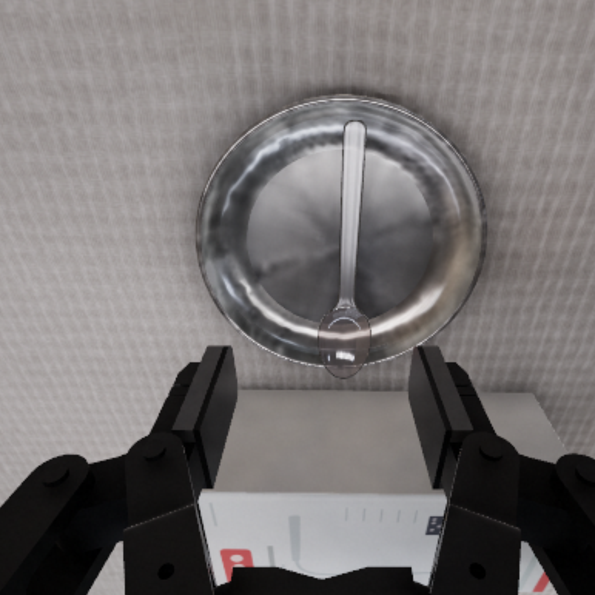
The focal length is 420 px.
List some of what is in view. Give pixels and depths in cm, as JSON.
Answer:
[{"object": "clear spoon", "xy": [341, 352], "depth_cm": 23.6}]

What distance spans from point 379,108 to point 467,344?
0.146 metres

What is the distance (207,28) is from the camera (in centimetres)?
17.9

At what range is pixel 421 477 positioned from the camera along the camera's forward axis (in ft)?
0.682

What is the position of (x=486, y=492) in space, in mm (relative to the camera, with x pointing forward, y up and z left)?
(78, -39, -37)

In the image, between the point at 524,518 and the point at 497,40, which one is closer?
the point at 524,518

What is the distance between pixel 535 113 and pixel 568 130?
18mm

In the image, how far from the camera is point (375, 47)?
17.7 cm

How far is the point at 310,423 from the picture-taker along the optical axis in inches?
9.59

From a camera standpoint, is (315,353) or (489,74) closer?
(489,74)

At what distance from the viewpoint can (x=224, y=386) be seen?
0.396 ft

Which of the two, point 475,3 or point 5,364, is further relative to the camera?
point 5,364

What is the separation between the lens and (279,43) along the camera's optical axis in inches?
7.06

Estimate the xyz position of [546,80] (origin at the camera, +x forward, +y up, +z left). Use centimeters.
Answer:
(17.8, 9.1, -10.6)

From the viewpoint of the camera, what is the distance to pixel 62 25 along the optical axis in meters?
0.182

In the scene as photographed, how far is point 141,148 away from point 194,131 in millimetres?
27

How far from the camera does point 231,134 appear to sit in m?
0.198

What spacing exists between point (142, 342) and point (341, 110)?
175 millimetres
